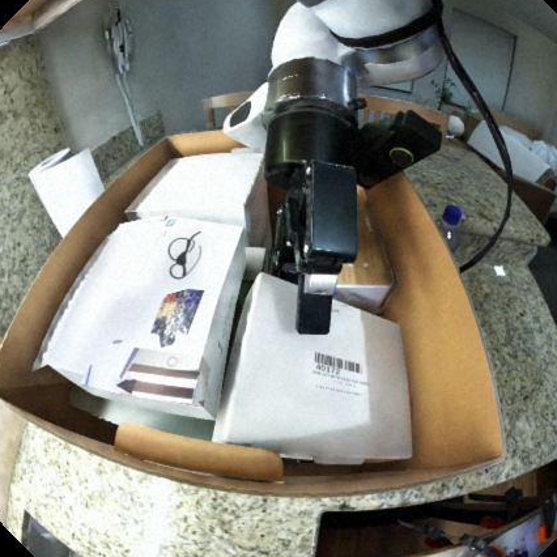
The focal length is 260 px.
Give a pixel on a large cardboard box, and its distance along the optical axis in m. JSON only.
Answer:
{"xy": [449, 327], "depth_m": 0.147}

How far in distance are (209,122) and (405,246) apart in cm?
104.4

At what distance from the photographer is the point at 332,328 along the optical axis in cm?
20.2

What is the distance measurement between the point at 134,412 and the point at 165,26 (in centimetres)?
124.7

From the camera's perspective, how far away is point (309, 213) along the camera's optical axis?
0.448 feet

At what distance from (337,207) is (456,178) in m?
0.63

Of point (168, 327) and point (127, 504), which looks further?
point (127, 504)

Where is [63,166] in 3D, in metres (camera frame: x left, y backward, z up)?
(0.360, -0.300, 0.184)

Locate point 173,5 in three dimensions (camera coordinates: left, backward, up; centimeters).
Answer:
(45.7, -58.9, 113.9)

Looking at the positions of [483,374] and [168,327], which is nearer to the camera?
[483,374]

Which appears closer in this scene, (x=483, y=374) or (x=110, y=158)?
(x=483, y=374)

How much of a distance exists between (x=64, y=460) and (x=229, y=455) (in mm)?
409

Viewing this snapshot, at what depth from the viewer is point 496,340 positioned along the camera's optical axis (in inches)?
14.21

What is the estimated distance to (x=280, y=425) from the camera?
0.14m

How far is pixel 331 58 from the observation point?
0.524 feet

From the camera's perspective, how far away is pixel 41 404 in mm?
140

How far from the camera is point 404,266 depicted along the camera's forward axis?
0.24 meters

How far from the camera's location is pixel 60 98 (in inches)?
14.53
